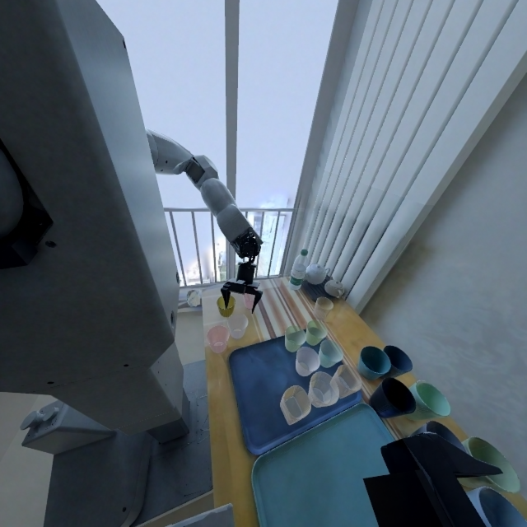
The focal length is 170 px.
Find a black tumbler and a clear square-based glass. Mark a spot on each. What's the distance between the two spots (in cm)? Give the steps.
Black tumbler: at (393, 398), depth ≈ 50.4 cm
Clear square-based glass: at (296, 406), depth ≈ 48.6 cm
Difference across the image ≈ 28.9 cm
Depth difference = 50.4 - 48.6 = 1.8 cm
Straight-line distance = √(difference across the image² + depth difference²) = √(28.9² + 1.8²) = 29.0 cm
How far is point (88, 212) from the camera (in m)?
0.165
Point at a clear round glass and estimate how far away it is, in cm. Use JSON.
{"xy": [318, 394], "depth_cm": 51.7}
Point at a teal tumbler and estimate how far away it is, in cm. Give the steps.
Pixel: (373, 355)
Opposite edges: (358, 370), (386, 353)
Apparent size = √((386 - 358)² + (370 - 353)²) = 33 px
Physical size ≈ 10.9 cm
Depth = focal length · physical size / apparent size = 170 · 10.9 / 33 = 56.2 cm
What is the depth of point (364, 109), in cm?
71.3
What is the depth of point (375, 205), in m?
0.690
